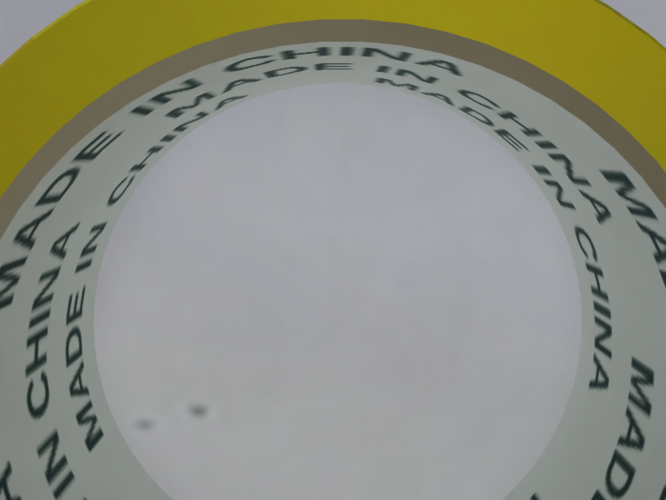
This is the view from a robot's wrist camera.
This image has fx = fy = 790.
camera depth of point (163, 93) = 0.078 m
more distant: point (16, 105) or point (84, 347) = Point (84, 347)
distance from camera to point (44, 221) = 0.086 m
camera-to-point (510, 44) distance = 0.073 m
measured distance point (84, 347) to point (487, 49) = 0.076 m
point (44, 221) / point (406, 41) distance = 0.043 m
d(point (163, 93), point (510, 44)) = 0.034 m
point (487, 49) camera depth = 0.073 m
